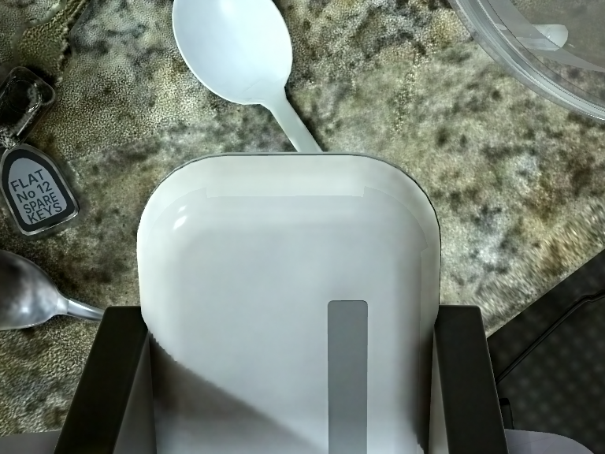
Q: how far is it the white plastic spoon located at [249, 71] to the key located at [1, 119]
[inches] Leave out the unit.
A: 3.7
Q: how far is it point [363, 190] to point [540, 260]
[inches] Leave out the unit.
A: 10.5
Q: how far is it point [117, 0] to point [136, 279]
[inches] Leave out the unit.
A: 4.3
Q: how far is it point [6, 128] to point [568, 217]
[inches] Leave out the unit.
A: 8.6
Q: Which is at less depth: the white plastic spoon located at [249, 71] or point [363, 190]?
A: point [363, 190]
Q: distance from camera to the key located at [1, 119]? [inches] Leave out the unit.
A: 14.1
